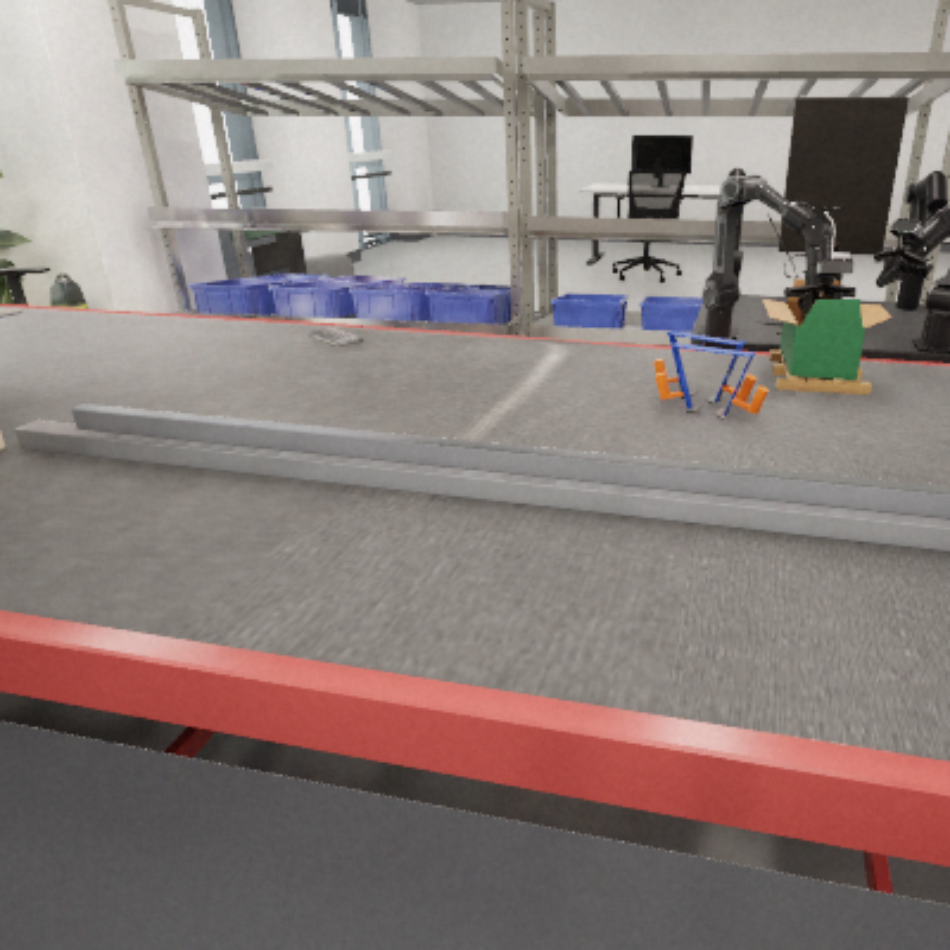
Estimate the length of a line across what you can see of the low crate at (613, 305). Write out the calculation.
Physical size: about 36.8 cm
Edge pixels: (553, 309), (624, 312)
Size in the image = sqrt((624 - 553)^2 + (312 - 309)^2) = 71 px
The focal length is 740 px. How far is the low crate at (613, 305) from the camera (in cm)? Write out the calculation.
Depth = focal length * physical size / size in the image = 740 * 36.8 / 71 = 383.5 cm
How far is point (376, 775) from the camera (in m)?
1.667
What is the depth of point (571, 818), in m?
1.566
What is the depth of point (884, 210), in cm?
214.8
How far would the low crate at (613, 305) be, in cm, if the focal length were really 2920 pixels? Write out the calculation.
Depth = focal length * physical size / size in the image = 2920 * 36.8 / 71 = 1513.5 cm
